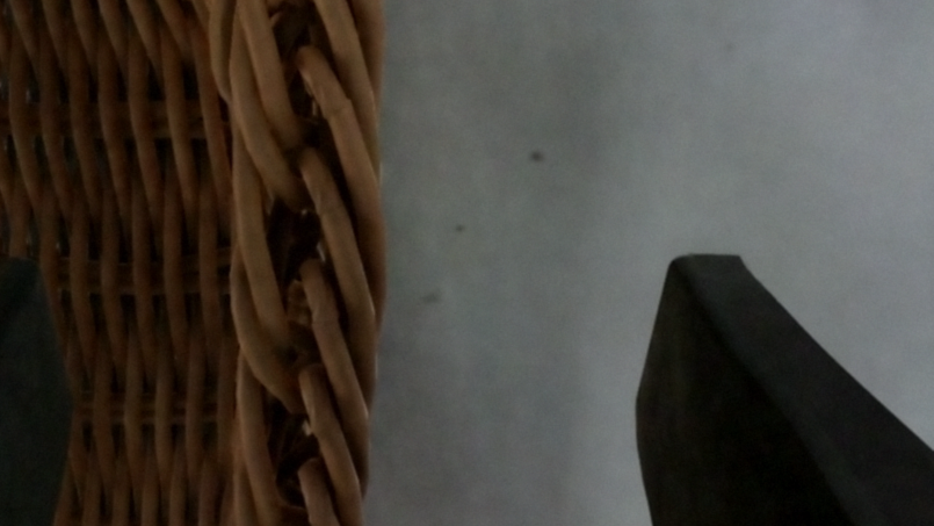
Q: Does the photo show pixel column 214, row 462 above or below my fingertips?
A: below
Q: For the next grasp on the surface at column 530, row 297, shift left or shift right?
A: right
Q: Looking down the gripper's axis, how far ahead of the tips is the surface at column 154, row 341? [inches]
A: 2.1
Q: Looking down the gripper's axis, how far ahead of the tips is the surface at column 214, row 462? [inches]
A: 1.8
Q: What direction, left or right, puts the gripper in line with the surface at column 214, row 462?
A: left
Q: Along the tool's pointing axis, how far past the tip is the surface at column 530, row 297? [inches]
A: 2.2
